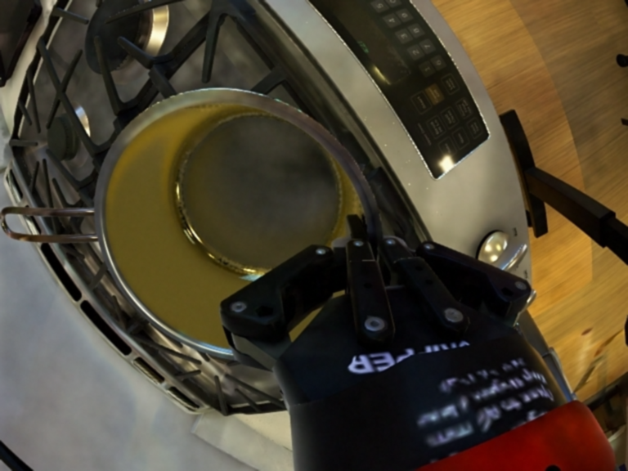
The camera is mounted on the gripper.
Checking: how far is the spot at pixel (356, 188) from my camera right now? Answer in mm. Just the number. 120
Given the stove grates at (224, 407) and the pot at (159, 220), return the one closer to the camera. pot
I'm trying to figure out how much farther back the black stove grate at (17, 153) is than the spot at pixel (417, 15). Any idea? Answer in mm. Just the number. 110
depth from camera for the spot at pixel (426, 29)
Answer in mm. Just the number. 191
